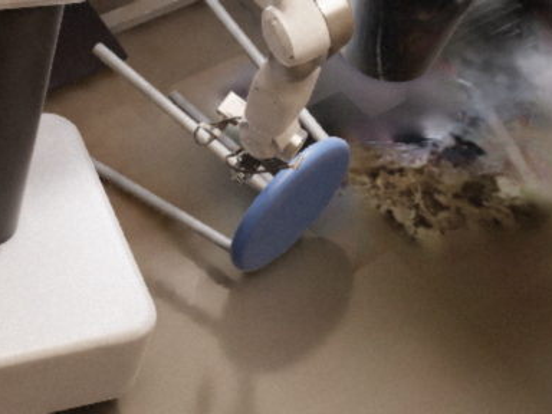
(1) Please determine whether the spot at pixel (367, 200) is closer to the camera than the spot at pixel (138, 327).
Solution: Nope.
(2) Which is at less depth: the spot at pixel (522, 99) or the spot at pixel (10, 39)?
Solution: The spot at pixel (10, 39).
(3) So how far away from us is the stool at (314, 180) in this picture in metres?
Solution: 2.66 metres.
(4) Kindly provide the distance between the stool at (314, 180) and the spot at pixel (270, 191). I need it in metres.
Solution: 0.14 metres.
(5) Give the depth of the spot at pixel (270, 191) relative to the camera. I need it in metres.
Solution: 2.55 metres.
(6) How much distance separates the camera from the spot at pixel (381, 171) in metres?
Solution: 3.08 metres.
